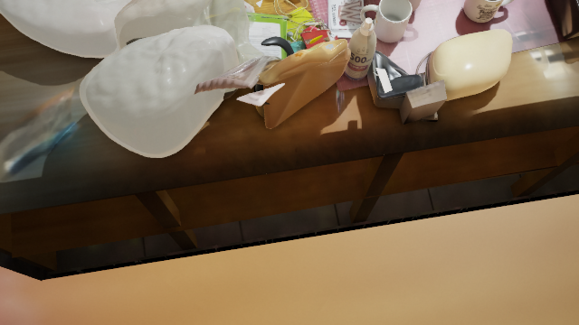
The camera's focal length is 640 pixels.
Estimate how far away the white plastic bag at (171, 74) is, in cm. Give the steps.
Physical span: about 33.6 cm
Edge pixels: (109, 137), (218, 27)
Apparent span = sqrt((218 - 109)^2 + (137 - 27)^2) = 155 px
Depth = focal length * physical span / apparent span = 640 * 33.6 / 155 = 138.7 cm
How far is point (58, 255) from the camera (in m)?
2.23
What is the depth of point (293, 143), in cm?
151.4
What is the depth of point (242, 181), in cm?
191.5
